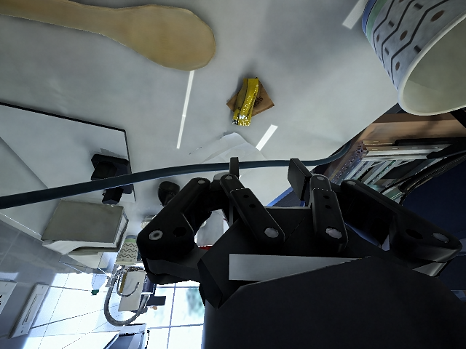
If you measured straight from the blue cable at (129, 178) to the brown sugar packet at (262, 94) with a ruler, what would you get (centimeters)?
19.7 cm
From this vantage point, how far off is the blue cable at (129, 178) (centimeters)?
15.9 cm
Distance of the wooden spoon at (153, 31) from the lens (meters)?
0.195 m
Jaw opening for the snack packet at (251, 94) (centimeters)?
2.6 cm
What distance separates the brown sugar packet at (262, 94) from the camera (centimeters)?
25.6 cm
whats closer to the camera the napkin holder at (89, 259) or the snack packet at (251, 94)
the snack packet
